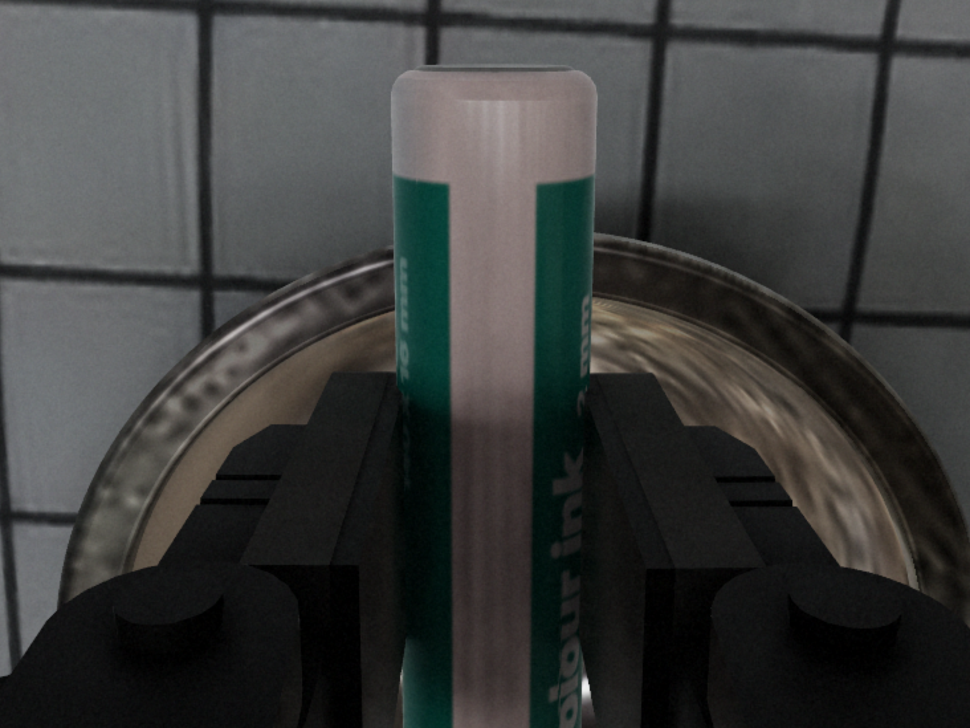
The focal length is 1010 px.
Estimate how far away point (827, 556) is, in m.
0.064
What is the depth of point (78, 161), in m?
0.174
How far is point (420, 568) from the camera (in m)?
0.083
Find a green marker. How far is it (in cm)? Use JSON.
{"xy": [513, 276], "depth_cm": 7.5}
